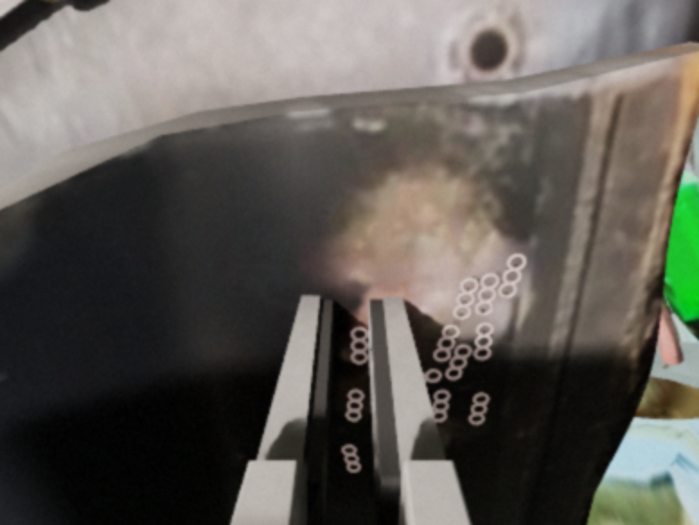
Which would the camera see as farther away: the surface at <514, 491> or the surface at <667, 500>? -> the surface at <667, 500>
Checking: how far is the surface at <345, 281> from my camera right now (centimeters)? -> around 10.0cm
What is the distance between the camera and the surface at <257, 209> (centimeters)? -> around 9.1cm
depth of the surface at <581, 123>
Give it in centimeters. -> around 8.5cm
